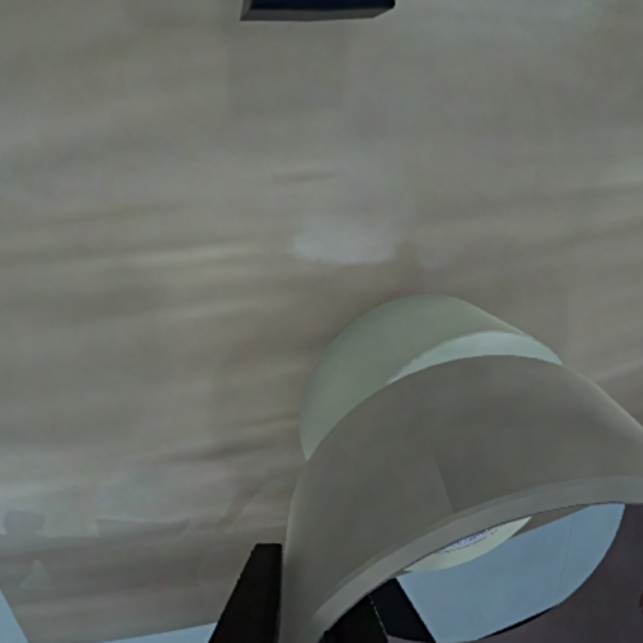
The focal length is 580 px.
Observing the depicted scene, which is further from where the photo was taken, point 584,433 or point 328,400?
point 328,400

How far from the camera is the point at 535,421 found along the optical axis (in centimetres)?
8.0

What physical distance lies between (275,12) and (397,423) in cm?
11.7

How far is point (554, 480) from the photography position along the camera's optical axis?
0.213 ft

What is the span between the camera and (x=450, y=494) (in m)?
0.070

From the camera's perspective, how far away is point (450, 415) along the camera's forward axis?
0.089 m

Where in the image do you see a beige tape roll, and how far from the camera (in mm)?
(414,452), 84 mm

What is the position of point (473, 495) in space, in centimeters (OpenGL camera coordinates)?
(1.9, -2.1, -6.7)

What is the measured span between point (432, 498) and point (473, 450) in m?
0.010

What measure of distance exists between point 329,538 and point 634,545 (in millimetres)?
80

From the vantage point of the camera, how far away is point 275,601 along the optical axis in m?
0.077

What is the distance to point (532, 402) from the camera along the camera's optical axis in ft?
0.286

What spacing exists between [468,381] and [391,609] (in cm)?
32.4

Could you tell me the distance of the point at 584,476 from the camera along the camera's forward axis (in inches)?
2.55

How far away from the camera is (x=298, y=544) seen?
3.61 inches

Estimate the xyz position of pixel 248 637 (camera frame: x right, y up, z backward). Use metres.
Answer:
(-0.009, -0.041, -0.068)
